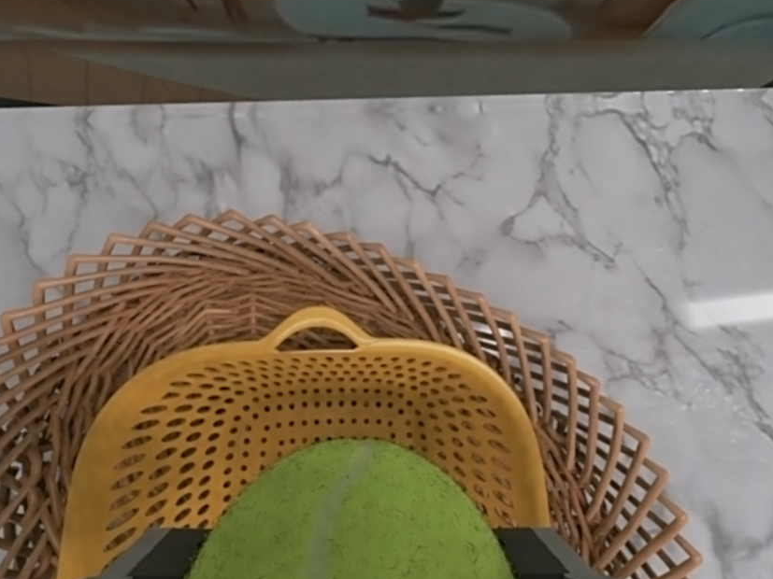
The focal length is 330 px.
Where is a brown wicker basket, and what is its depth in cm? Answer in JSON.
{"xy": [314, 283], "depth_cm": 17.4}
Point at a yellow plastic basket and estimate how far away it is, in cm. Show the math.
Location: (141, 388)
Endpoints: (75, 463), (522, 404)
Size in the image = sqrt((522 - 75)^2 + (463 - 404)^2) = 451 px
True size: about 15.3 cm
Depth = focal length * true size / size in the image = 330 * 15.3 / 451 = 11.2 cm
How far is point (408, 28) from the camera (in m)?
0.45
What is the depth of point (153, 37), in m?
0.50
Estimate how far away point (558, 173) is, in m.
0.23
